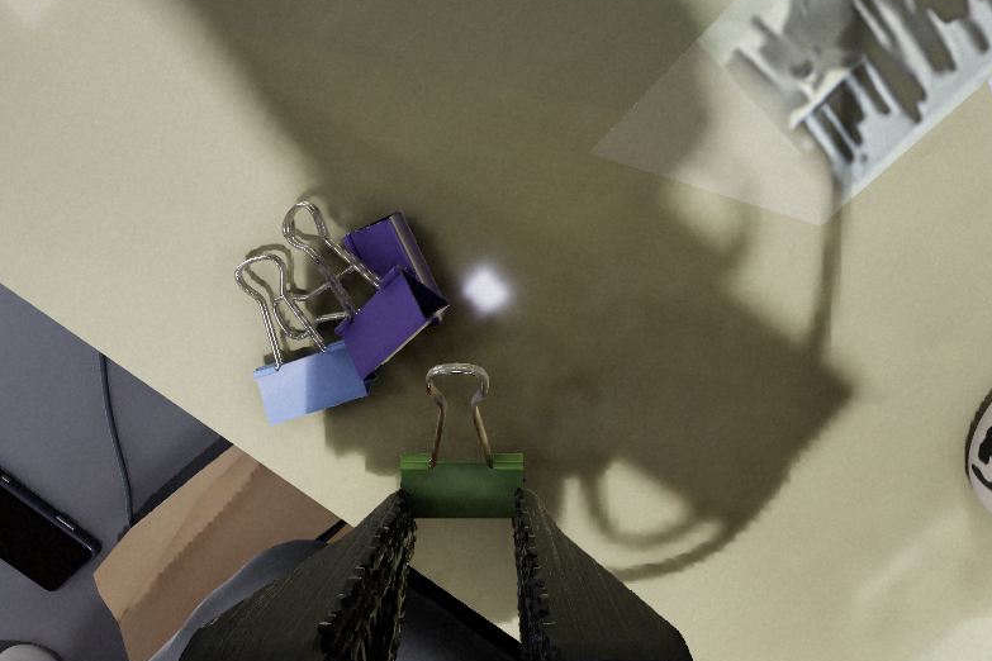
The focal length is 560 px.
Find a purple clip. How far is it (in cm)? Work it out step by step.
Location: (390, 304)
Opposite edges: (288, 211), (406, 342)
Apparent size = √((406 − 288)² + (342 − 211)²) = 176 px
Actual size ≈ 5.0 cm
Distance from the camera = focal length × actual size ÷ apparent size = 560 × 5.0 ÷ 176 = 15.9 cm
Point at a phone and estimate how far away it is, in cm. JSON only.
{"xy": [10, 503], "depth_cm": 53.4}
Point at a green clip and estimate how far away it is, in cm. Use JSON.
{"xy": [480, 500], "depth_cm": 14.8}
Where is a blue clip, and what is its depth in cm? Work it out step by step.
Location: (289, 400)
Opposite edges: (275, 254), (324, 408)
Apparent size = √((324 − 275)² + (408 − 254)²) = 162 px
Actual size ≈ 4.7 cm
Distance from the camera = focal length × actual size ÷ apparent size = 560 × 4.7 ÷ 162 = 16.2 cm
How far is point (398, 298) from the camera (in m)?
0.147
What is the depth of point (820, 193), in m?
0.155
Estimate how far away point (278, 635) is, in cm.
8.4
